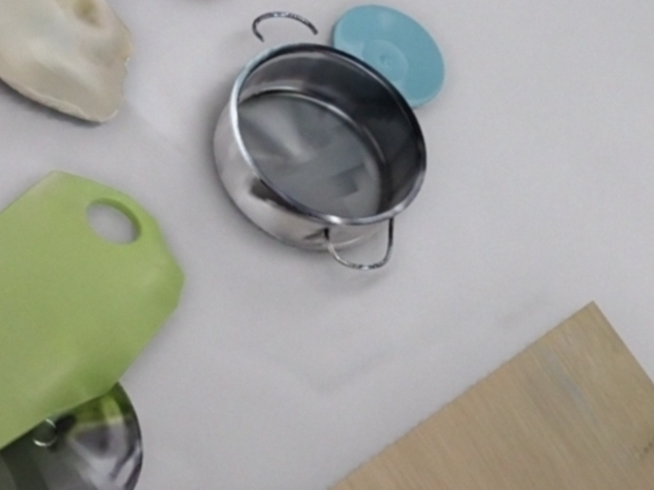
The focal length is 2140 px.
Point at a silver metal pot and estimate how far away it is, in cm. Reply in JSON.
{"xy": [365, 160], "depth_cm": 99.9}
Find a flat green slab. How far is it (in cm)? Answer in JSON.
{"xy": [37, 356], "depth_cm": 85.9}
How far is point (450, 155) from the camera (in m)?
1.025
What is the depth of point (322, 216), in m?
0.928
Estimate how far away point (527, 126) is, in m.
1.057
